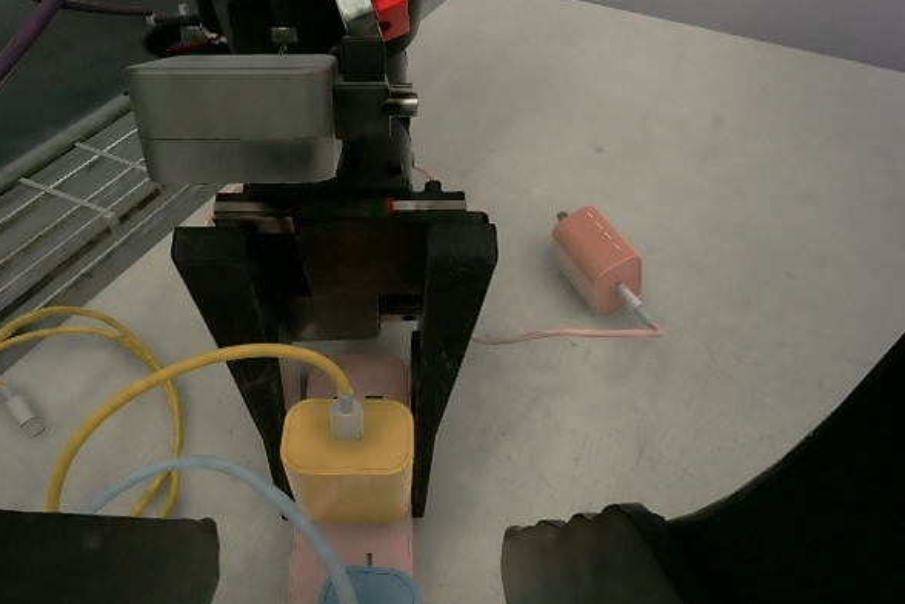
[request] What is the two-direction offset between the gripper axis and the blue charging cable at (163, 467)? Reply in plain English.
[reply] In gripper coordinates, pointing the fingers straight at the blue charging cable at (163, 467) calls for a shift of 55 mm left and 14 mm down.
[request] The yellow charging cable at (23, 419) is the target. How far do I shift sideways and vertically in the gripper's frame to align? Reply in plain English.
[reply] Move the gripper 167 mm left and 59 mm down.
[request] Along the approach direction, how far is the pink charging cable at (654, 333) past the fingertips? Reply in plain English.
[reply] Roughly 145 mm.
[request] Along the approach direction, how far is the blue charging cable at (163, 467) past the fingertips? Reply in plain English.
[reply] Roughly 35 mm.
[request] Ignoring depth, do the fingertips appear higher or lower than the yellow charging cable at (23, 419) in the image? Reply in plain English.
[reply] The fingertips are lower in the image.
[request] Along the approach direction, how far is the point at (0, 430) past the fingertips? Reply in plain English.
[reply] Roughly 135 mm.
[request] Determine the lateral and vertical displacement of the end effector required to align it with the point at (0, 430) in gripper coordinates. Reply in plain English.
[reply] In the gripper's own frame, pointing the fingers straight at the point at (0, 430) calls for a shift of 179 mm left and 65 mm down.
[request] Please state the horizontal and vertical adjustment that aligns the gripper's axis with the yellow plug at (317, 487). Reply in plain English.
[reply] The in-plane displacement from the gripper axis to the yellow plug at (317, 487) amounts to 21 mm left and 42 mm down.
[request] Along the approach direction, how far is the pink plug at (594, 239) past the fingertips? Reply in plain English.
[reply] Roughly 200 mm.
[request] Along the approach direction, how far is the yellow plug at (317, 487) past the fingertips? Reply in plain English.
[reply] Roughly 64 mm.
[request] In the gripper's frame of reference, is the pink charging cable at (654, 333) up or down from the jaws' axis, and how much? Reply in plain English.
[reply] The up/down move of the end effector in its own frame that lines it up with the pink charging cable at (654, 333) is 21 mm down.
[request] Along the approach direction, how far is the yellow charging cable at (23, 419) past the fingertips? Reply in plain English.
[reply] Roughly 135 mm.
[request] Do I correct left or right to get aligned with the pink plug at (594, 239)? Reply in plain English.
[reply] The pink plug at (594, 239)? right.
